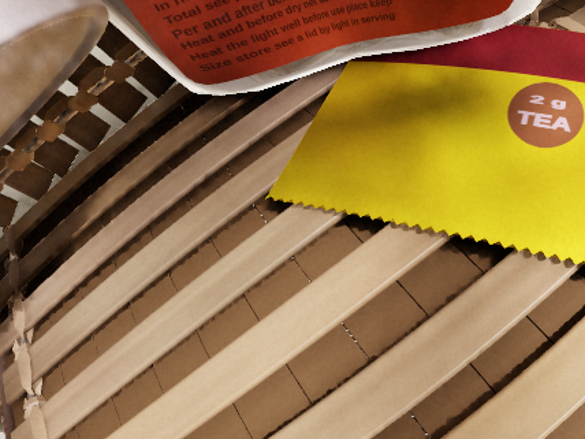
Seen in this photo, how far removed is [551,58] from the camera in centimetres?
7.4

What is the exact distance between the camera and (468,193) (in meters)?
0.065

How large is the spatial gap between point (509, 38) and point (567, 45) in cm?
1.1

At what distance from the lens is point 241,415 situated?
0.209ft

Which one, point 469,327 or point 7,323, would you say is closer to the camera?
point 469,327

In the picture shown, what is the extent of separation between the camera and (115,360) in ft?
0.242

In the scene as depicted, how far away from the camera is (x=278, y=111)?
0.304 ft

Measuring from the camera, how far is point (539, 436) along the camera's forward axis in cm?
4.4

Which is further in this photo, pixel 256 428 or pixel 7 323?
pixel 7 323

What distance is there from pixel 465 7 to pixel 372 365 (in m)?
0.063

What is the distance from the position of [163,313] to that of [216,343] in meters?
0.011

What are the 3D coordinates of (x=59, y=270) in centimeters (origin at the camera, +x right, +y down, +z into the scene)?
(-5.0, 1.0, 9.4)

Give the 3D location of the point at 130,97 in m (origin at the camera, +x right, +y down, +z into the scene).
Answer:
(-0.042, -0.032, 0.117)

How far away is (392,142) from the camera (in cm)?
7.5

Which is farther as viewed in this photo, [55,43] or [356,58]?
[356,58]

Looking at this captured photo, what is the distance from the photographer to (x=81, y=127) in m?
0.115
